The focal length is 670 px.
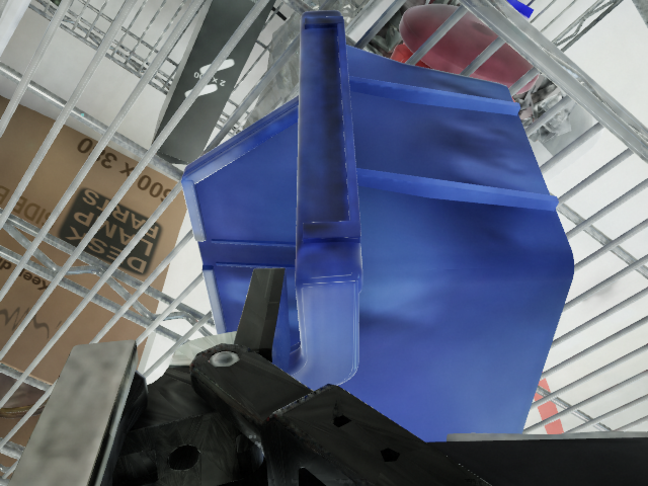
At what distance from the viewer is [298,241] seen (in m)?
0.166

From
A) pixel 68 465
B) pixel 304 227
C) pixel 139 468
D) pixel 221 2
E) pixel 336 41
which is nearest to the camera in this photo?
pixel 68 465

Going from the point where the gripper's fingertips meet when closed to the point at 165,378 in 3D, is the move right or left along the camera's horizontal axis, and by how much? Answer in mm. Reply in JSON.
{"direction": "left", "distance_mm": 63}

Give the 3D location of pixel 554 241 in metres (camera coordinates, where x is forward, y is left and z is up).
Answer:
(0.190, -0.065, 0.000)

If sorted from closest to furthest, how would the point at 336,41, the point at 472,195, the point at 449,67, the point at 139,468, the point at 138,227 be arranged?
the point at 139,468
the point at 472,195
the point at 336,41
the point at 449,67
the point at 138,227

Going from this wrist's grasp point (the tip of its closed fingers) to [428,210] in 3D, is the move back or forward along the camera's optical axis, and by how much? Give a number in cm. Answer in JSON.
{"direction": "forward", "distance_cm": 2.1}

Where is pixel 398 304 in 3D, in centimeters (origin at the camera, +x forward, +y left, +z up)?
(18.0, -2.0, -1.6)

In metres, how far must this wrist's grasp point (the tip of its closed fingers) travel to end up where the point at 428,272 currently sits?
0.010

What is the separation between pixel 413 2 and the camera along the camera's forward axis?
769mm

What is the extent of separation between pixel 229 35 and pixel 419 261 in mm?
669

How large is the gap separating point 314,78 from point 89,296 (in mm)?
227

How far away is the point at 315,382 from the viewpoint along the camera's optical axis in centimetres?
18.6

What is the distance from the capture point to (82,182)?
1140 millimetres

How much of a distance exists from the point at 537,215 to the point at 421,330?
1.90 inches

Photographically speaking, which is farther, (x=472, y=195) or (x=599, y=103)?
(x=599, y=103)

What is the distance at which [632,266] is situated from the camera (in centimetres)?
33.5

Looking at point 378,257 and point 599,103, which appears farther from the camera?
point 599,103

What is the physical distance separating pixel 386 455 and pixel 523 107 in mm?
782

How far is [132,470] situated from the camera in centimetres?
11.0

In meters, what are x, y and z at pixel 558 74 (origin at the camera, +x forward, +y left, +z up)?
(0.263, -0.092, 0.066)

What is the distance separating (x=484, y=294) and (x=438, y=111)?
0.074 m

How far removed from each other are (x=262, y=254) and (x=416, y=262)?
0.547 feet

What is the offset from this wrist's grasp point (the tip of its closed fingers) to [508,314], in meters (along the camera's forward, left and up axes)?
(0.024, -0.019, -0.012)

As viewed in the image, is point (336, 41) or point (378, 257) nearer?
point (378, 257)

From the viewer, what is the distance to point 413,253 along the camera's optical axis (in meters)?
0.177

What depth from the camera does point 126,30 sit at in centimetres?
91.4

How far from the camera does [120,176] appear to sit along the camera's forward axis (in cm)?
119.1
